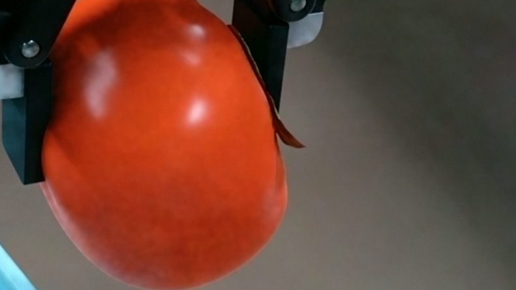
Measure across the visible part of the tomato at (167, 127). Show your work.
Physical size ≈ 6.8 cm
Endpoints: (46, 199), (261, 73)
Apparent size = √((261 − 46)² + (199 − 73)²) = 249 px
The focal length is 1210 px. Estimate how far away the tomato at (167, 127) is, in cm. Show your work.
Distance from the camera = focal length × physical size ÷ apparent size = 1210 × 6.8 ÷ 249 = 33.0 cm
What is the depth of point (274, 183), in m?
0.328
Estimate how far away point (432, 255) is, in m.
0.652
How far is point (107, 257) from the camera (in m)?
0.331
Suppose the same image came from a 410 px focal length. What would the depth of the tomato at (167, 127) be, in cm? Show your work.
Distance from the camera = focal length × physical size ÷ apparent size = 410 × 6.8 ÷ 249 = 11.2 cm
